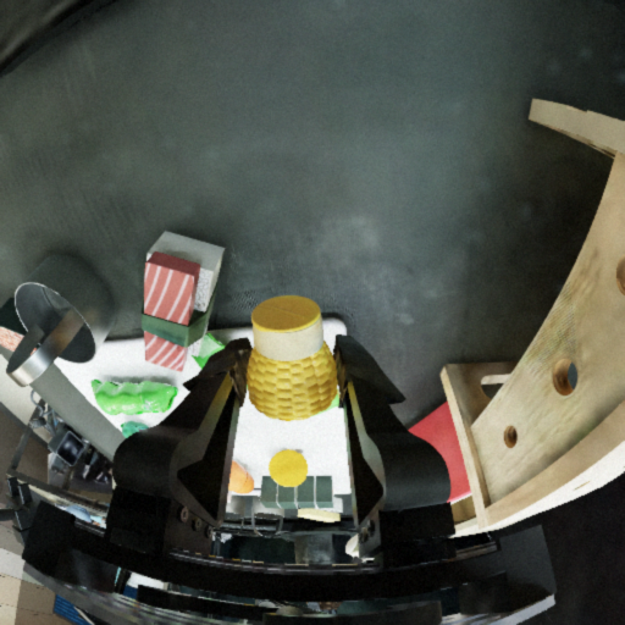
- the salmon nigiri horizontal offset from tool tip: 2.4 inches left
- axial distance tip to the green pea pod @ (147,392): 1.2 inches
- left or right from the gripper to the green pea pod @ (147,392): left
